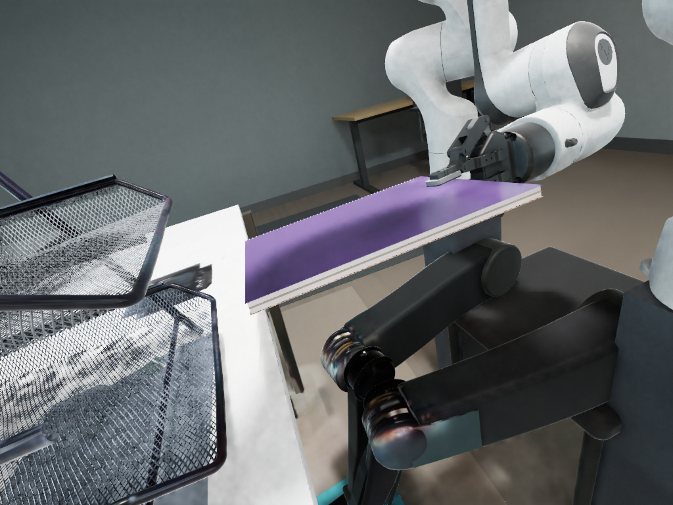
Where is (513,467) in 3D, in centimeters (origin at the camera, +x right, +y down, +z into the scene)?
(47.2, 57.4, 87.8)

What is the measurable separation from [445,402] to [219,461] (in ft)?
1.213

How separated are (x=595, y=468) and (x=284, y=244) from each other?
0.690 metres

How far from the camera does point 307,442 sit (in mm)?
1080

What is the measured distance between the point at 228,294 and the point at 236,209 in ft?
1.668

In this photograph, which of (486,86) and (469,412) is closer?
(469,412)

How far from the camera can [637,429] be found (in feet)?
1.612

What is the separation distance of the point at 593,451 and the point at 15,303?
2.571ft

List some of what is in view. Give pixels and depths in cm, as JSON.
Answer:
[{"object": "black mesh file tray", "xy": [43, 300], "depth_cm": 13.5}]

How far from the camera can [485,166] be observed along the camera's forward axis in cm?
40.1

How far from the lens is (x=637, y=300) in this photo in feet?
1.395

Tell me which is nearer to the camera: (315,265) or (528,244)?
(315,265)

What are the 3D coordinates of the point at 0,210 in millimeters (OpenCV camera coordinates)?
(-325, -40, 319)

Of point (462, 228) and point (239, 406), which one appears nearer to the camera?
point (462, 228)

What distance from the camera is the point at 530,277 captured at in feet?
2.780

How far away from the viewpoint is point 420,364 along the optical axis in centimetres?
125.1

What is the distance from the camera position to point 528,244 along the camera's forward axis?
70.81 inches

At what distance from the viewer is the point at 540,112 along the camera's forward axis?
0.434 metres
